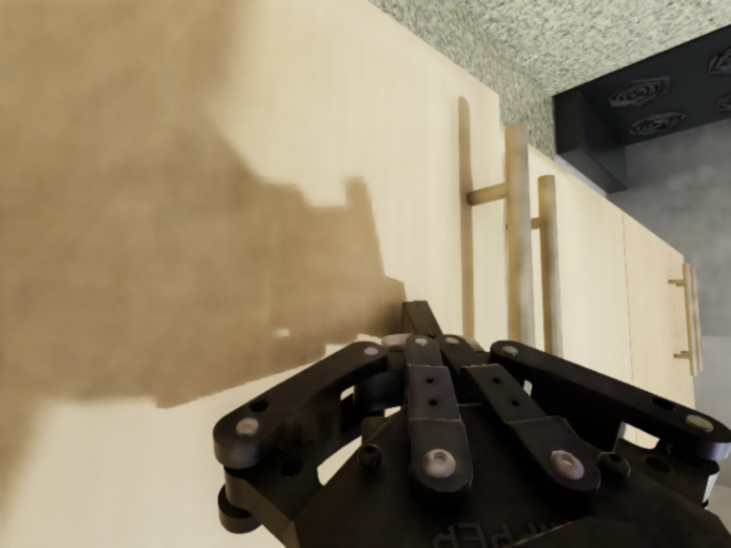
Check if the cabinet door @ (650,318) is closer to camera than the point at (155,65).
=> no
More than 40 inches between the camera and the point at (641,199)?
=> yes
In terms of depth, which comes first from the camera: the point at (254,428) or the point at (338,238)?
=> the point at (254,428)
